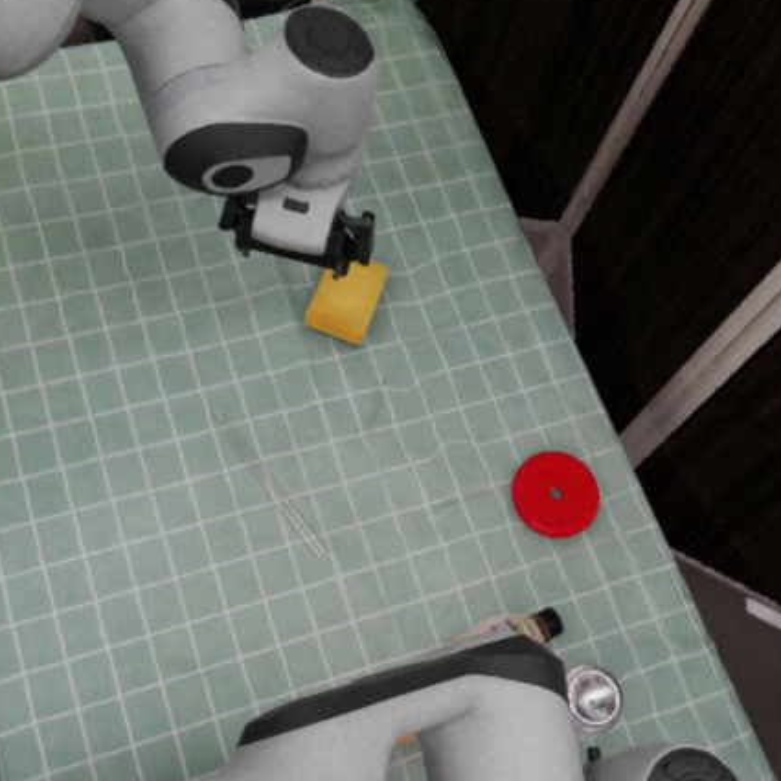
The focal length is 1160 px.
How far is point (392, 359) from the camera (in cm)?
130.1
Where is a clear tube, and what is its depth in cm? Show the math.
Location: (265, 482)
Endpoints: (213, 410), (322, 554)
Span in pixels = sqrt((322 - 213)**2 + (554 - 410)**2) = 181 px
Physical span ~ 19.1 cm
Distance from the camera = focal length * physical span / span in pixels = 1160 * 19.1 / 181 = 122.4 cm
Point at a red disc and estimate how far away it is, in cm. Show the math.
Location: (546, 476)
Endpoints: (523, 463), (587, 527)
Span in pixels = sqrt((587 - 523)**2 + (527 - 463)**2) = 91 px
Physical span ~ 9.7 cm
Distance from the camera = focal length * physical span / span in pixels = 1160 * 9.7 / 91 = 123.6 cm
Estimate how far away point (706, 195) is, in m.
1.471
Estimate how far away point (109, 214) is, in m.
1.304
